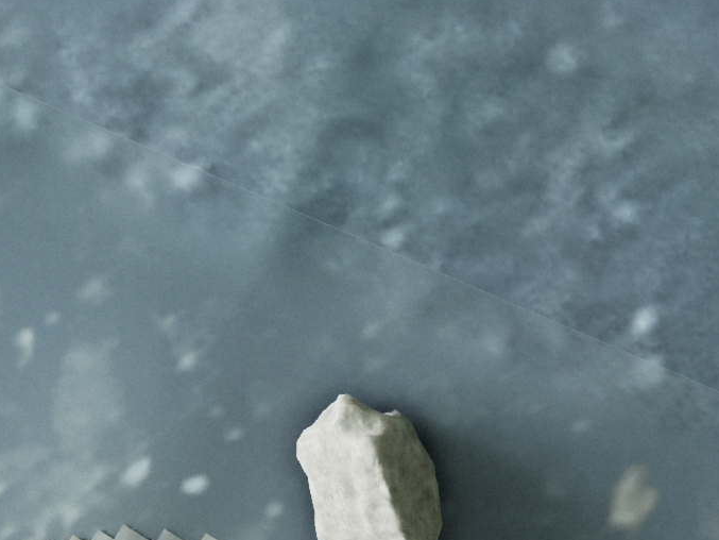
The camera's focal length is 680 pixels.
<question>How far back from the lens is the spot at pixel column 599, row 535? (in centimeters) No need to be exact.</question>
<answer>The spot at pixel column 599, row 535 sits about 15 cm away.</answer>
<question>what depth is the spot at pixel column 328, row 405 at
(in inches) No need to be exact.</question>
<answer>Close to 6 in.</answer>
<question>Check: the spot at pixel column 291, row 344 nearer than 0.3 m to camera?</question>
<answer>yes</answer>
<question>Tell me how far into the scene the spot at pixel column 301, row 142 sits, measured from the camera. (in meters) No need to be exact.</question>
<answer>It's 0.14 m away.</answer>
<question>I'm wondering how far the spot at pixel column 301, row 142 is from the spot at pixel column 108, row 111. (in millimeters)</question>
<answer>They're about 42 mm apart.</answer>
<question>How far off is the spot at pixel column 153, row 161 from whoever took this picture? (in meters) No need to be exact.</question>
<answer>0.14 m, roughly.</answer>
